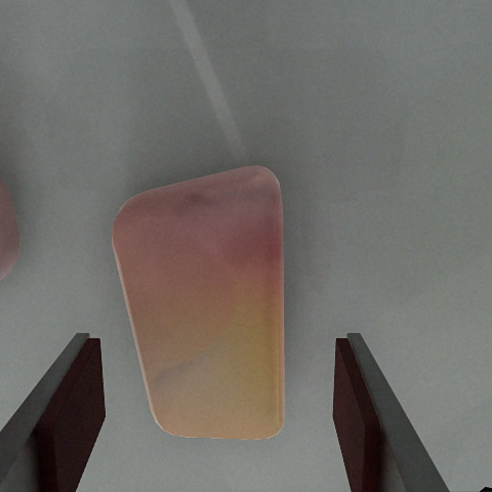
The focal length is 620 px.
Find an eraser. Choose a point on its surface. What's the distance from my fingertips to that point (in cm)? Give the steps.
Where the fingertips would meet: at (218, 377), depth ≈ 16.4 cm
Eraser: at (228, 326), depth ≈ 16.7 cm
Ahead = object depth - fingertip depth = 16.7 - 16.4 = 0.3 cm
Right of the fingertips ≈ 0.2 cm
Down from the fingertips ≈ -1.3 cm
Straight-line distance = √(ahead² + right² + down²) = √(0.3² + 0.2² + (-1.3)²) = 1.3 cm
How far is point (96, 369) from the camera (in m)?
0.156
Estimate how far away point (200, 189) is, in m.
0.156
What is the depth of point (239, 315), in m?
0.165
